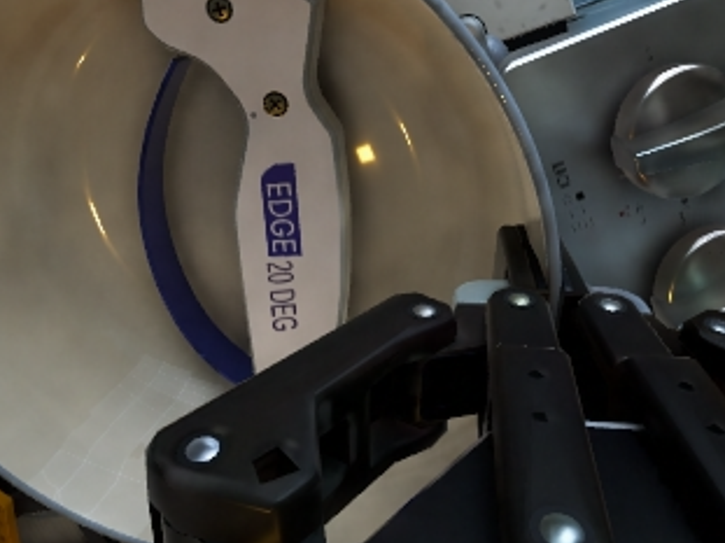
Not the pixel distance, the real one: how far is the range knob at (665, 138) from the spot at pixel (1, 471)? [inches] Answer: 9 inches
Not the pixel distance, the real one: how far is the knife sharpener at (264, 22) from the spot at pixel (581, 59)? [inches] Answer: 5 inches
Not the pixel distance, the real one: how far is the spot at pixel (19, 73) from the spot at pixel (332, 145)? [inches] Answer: 4 inches
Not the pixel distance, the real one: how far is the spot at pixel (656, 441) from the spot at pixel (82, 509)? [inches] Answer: 7 inches
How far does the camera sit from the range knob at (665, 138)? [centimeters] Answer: About 22 centimeters from the camera.
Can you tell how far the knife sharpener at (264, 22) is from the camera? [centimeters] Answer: I'd say 17 centimeters.
